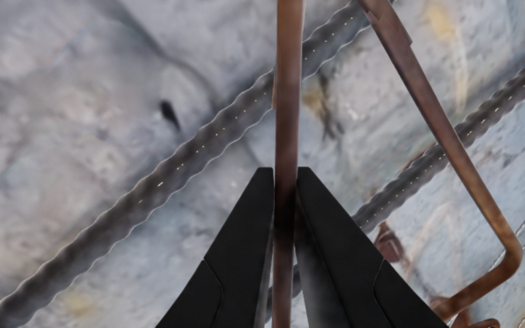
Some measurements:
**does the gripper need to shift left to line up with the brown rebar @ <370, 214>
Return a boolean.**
False

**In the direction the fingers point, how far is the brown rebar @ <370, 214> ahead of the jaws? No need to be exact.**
0.03 m more.

